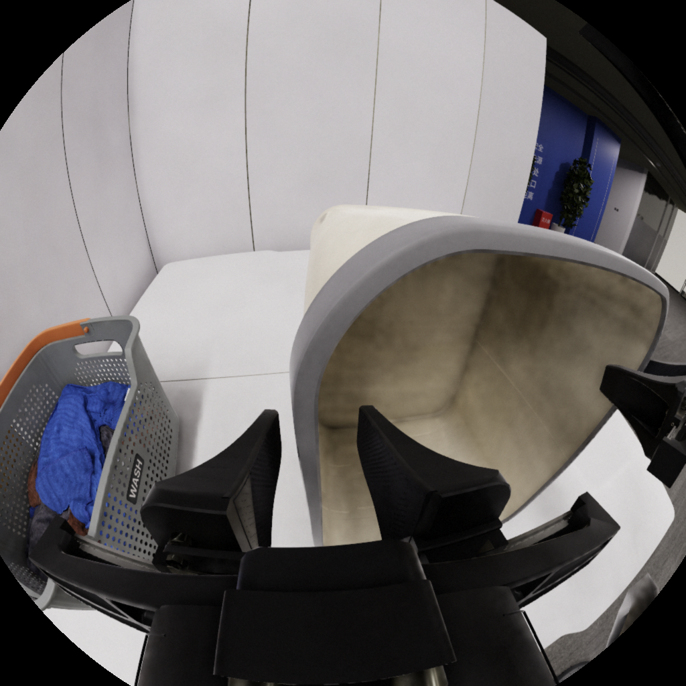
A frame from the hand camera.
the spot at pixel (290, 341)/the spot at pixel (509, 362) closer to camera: spot at pixel (509, 362)
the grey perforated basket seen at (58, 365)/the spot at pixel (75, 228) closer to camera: grey perforated basket seen at (58, 365)
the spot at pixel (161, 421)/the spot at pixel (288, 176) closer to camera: spot at pixel (161, 421)
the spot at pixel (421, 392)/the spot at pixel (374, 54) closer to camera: spot at pixel (421, 392)
